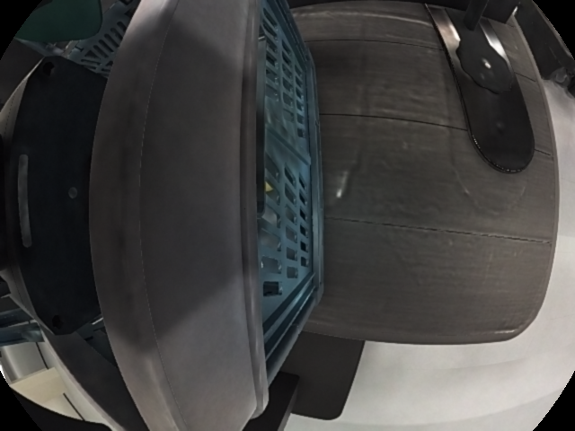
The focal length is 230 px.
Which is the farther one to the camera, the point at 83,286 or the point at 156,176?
the point at 83,286

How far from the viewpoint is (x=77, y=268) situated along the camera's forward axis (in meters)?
0.045

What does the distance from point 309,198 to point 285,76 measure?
81 millimetres

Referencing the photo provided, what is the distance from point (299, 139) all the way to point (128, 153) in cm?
12.1

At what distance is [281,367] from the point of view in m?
0.761

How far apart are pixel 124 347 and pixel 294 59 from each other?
163mm

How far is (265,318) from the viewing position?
77 millimetres

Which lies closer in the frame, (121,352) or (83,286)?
(121,352)

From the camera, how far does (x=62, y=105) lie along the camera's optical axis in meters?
0.035

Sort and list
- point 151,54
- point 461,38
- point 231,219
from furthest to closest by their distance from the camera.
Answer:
point 461,38, point 231,219, point 151,54

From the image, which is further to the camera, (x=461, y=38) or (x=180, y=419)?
(x=461, y=38)

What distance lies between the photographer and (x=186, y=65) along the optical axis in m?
0.027

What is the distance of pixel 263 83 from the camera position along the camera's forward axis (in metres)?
0.068

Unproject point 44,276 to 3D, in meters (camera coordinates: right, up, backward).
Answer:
(-0.064, -0.016, -0.032)

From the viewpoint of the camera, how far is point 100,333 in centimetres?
7.4

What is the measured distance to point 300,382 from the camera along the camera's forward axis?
0.741m

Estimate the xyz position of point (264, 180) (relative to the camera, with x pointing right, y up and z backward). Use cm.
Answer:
(-0.7, 1.1, -6.8)

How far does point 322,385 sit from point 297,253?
0.898 metres

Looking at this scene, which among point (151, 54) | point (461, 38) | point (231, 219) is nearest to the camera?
point (151, 54)

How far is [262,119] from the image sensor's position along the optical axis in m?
0.068

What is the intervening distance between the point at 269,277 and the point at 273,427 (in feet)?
2.398

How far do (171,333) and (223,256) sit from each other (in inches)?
0.67

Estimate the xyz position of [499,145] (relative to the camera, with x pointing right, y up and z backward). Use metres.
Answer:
(0.169, 0.055, -0.116)
